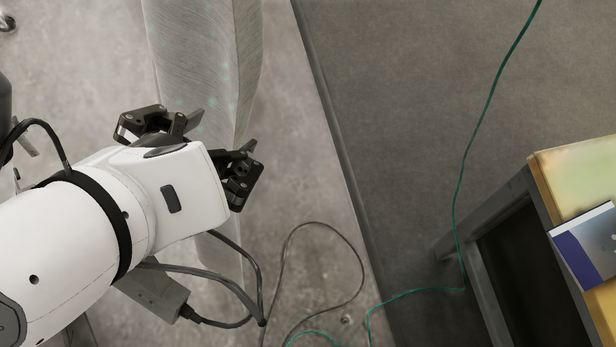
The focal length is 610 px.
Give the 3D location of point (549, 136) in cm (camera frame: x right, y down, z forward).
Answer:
(89.4, -13.7, 226.7)

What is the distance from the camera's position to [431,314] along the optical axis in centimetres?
198.4

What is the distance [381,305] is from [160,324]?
2.293 ft

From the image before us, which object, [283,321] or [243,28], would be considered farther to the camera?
[283,321]

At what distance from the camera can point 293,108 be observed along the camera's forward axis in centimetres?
219.7

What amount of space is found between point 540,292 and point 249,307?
1.330 metres

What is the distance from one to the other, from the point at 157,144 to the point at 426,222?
168.9 cm

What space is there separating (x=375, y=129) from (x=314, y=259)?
20.79 inches

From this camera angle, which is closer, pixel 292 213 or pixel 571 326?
pixel 571 326

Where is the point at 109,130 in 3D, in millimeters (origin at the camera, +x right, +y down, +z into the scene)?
(-679, -147, 2092)

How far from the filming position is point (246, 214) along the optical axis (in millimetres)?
2038

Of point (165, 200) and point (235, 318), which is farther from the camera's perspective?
point (235, 318)

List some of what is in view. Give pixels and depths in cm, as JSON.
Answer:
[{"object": "teal cable", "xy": [488, 99], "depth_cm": 108.6}, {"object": "book", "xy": [586, 233], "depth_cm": 127.4}]

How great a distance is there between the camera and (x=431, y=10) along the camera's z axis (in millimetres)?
2413

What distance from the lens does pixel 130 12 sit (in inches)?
89.17

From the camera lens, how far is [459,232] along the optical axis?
183.5 cm

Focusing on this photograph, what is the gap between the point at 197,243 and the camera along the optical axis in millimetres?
1681

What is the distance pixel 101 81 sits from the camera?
2155 millimetres
